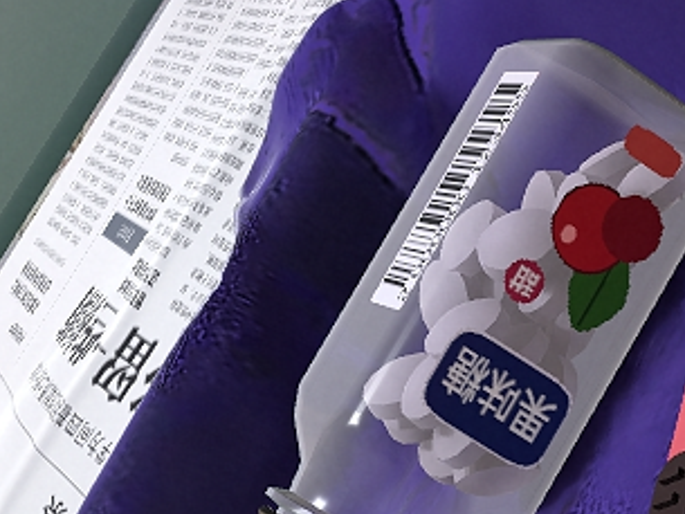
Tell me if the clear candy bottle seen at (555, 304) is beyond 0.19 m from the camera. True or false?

True

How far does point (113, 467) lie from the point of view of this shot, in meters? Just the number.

0.326

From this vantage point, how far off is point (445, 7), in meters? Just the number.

0.334

